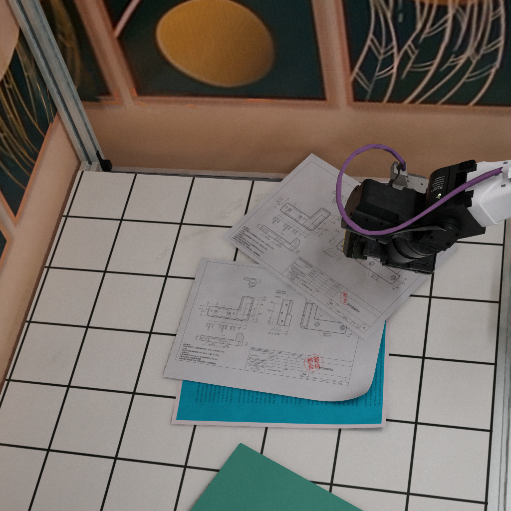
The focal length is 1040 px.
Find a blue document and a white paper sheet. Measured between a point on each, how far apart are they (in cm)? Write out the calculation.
Blue document: pixel (251, 408), depth ≈ 144.4 cm
White paper sheet: pixel (274, 344), depth ≈ 149.3 cm
Gap across the image ≈ 9.1 cm
Depth gap = 149.3 - 144.4 = 4.9 cm
Total distance = √(gap across the image² + depth gap²) = √(9.1² + 4.9²) = 10.3 cm
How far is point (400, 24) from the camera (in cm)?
143.7
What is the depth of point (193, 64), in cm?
157.4
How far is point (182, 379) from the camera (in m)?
1.483
